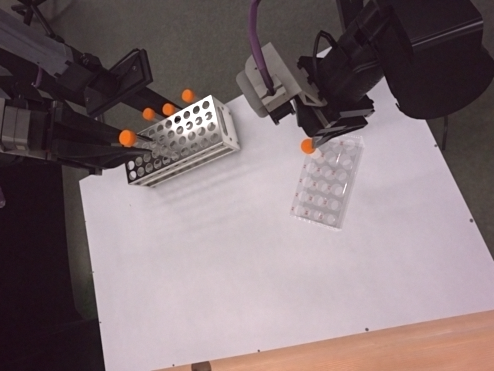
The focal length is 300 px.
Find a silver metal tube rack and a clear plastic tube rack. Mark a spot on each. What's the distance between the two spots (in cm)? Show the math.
Silver metal tube rack: at (187, 147), depth ≈ 58.6 cm
Clear plastic tube rack: at (322, 203), depth ≈ 46.6 cm
Gap in the image plane ≈ 25.7 cm
Depth gap = 58.6 - 46.6 = 12.0 cm
Straight-line distance = √(gap in the image plane² + depth gap²) = √(25.7² + 12.0²) = 28.4 cm
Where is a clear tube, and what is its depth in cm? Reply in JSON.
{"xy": [144, 142], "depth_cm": 43.1}
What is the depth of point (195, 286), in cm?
62.6
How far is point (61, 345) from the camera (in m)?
1.291
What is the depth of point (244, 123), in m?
0.626
